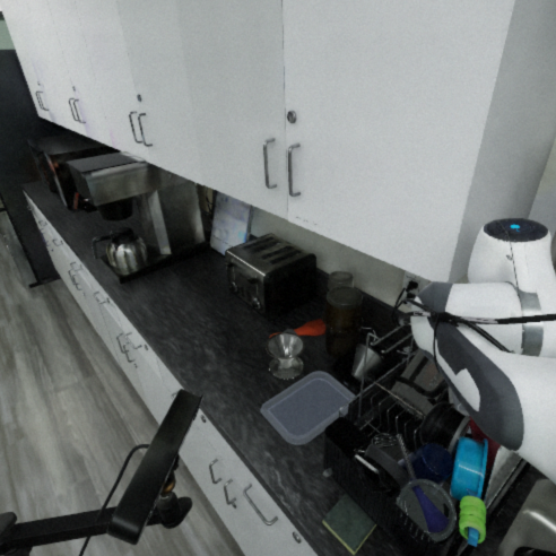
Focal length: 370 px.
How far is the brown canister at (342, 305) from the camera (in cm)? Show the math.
Actual span ≈ 13.5 cm
Edge pixels: (342, 286), (342, 333)
Apparent span = 333 - 286 = 47 px
Distance from the camera = focal length · actual span / apparent span = 370 · 13.5 / 47 = 106.3 cm
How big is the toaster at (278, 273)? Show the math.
Actual span ≈ 34.7 cm
Edge pixels: (230, 292), (317, 259)
Apparent span = √((317 - 230)² + (292 - 259)²) = 93 px
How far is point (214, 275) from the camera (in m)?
1.548
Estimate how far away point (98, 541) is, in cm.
147.9
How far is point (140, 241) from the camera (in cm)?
157.5
